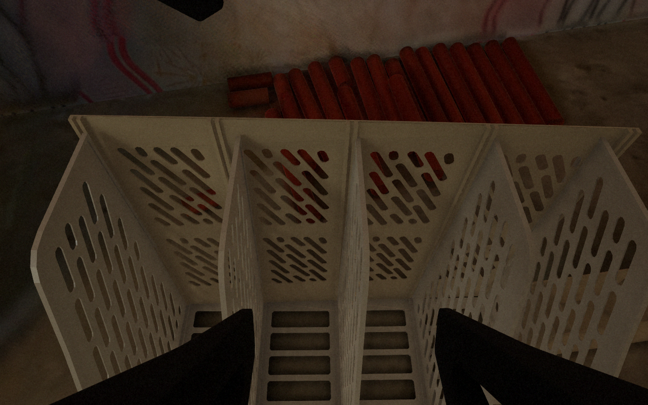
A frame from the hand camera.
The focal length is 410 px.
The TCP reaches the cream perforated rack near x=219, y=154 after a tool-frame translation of 7 centimeters to the left, 1 centimeter up and 17 centimeters forward.
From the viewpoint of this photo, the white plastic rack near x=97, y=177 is 26 centimeters away.
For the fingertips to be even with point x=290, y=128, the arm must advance 16 centimeters.
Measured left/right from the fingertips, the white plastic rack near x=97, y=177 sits 15 centimeters to the left.
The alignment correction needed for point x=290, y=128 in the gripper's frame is 3 centimeters to the left and 3 centimeters up.
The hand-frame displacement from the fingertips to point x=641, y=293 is 16 centimeters to the right, 5 centimeters down and 10 centimeters forward.
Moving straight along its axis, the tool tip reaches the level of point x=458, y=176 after 18 centimeters.
